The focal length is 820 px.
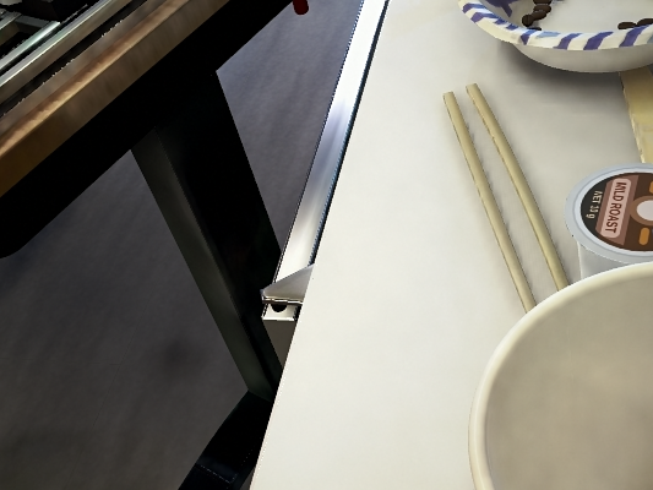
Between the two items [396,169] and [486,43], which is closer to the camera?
[396,169]

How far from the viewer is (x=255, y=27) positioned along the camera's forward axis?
88.0cm

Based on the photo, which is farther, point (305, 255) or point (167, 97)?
point (167, 97)

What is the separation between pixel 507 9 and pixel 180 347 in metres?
1.148

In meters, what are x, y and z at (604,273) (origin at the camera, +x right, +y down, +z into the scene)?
(0.062, 0.006, 0.184)

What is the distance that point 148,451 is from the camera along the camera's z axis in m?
1.356

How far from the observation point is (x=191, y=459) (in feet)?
4.354

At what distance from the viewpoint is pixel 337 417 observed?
0.309m

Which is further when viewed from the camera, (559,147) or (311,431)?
(559,147)

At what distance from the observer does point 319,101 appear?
6.374 ft

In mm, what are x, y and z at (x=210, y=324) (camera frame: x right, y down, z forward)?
(-216, 147, 1524)

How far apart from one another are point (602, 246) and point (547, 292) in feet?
0.179

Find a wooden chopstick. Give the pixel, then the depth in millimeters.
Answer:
[561, 281], 326 millimeters

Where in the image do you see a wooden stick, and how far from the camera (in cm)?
[478,181], 37.5 cm

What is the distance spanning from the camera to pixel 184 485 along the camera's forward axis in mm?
1137

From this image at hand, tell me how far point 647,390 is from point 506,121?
0.222 m

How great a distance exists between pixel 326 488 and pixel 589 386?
0.119 metres

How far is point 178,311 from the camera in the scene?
1.562 meters

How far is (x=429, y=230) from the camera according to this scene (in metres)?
0.366
